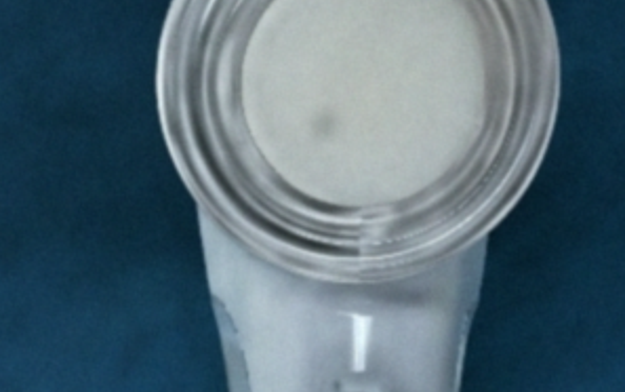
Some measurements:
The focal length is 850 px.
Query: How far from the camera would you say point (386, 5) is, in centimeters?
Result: 10.4 centimeters
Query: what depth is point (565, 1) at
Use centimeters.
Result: 21.0 centimeters
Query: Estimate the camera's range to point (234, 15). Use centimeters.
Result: 11.1 centimeters
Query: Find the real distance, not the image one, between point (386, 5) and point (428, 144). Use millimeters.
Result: 18 millimeters
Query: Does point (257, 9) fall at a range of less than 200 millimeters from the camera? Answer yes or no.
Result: yes
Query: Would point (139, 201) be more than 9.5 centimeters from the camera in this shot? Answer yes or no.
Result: yes
